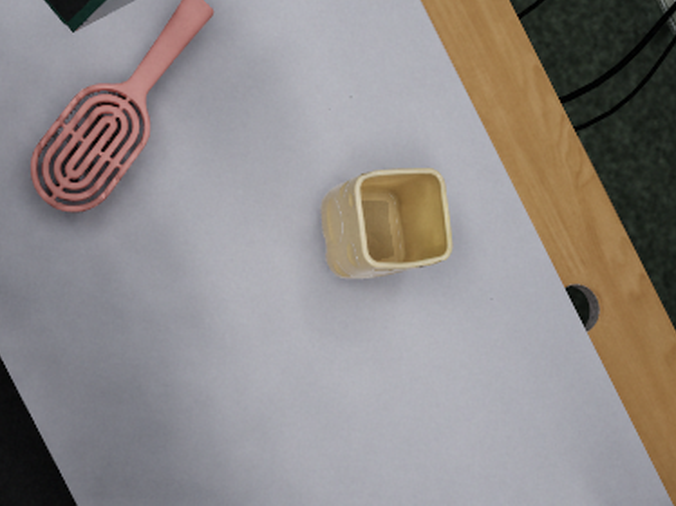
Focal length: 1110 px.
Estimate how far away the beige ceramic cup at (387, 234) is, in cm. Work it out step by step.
Physical size ≈ 9.1 cm
Edge pixels: (379, 170), (392, 274)
Apparent size = √((392 - 379)² + (274 - 170)²) = 105 px
Depth = focal length × physical size / apparent size = 1110 × 9.1 / 105 = 96.2 cm
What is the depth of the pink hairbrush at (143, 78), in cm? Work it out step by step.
Physical size ≈ 22.4 cm
Edge pixels: (46, 203), (204, 1)
Apparent size = √((204 - 46)² + (203 - 1)²) = 256 px
Depth = focal length × physical size / apparent size = 1110 × 22.4 / 256 = 97.1 cm
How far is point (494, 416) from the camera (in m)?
1.05
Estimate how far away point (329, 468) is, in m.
1.00
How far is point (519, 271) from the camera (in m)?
1.07
